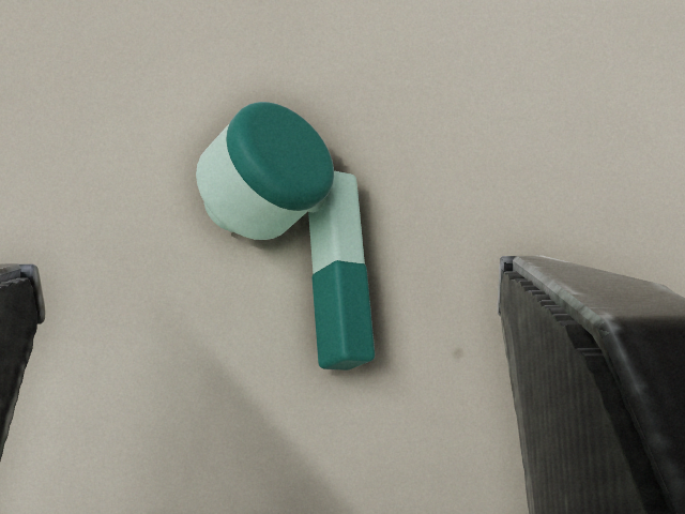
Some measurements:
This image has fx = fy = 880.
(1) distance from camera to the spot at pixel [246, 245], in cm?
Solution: ~11 centimeters
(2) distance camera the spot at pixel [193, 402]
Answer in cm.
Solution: ~10 centimeters
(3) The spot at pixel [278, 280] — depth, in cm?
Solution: ~11 centimeters
